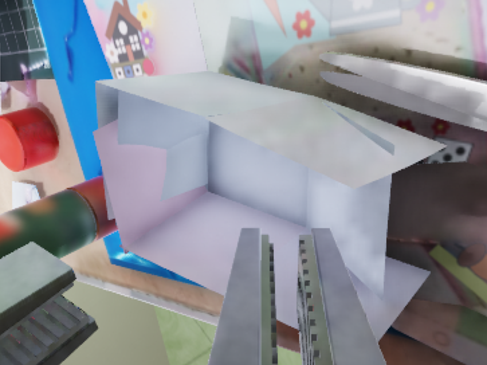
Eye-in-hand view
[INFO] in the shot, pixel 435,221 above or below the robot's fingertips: above
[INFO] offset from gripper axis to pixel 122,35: left: 0.07 metres, up: 0.04 metres
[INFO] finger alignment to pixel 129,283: left: 0.08 metres, down: 0.11 metres
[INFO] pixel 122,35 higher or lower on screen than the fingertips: higher
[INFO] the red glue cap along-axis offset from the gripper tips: 0.16 metres
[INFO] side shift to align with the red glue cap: left: 0.13 metres
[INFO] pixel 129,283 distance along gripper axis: 0.15 metres
